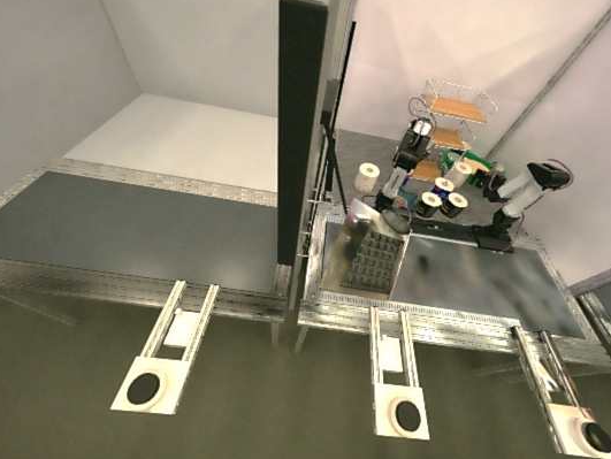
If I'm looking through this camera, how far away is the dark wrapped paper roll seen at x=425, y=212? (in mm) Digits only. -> 1163
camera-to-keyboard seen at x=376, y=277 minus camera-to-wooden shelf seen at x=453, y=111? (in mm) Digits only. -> -497
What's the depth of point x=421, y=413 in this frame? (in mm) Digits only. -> 713
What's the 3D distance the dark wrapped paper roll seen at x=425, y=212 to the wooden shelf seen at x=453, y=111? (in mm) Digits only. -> 520
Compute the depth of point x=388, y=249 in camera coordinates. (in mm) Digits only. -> 641
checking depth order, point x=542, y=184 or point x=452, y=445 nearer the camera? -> point x=542, y=184
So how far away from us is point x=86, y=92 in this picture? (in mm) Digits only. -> 1317
